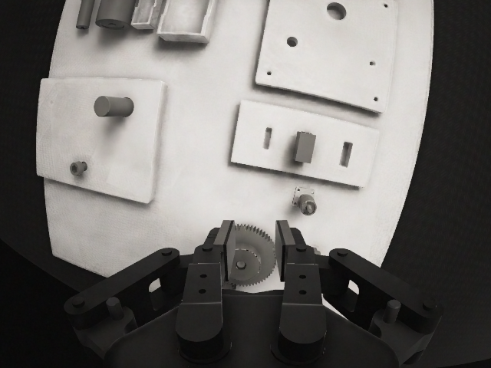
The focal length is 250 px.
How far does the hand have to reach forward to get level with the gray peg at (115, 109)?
About 2.8 centimeters
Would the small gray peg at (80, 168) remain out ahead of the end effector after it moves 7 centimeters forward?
No
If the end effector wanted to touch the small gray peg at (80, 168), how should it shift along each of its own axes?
Left 15.7 centimeters, up 3.7 centimeters, forward 4.5 centimeters
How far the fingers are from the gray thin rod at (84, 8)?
About 26.1 centimeters
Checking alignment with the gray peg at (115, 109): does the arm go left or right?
Left
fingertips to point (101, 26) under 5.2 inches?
No
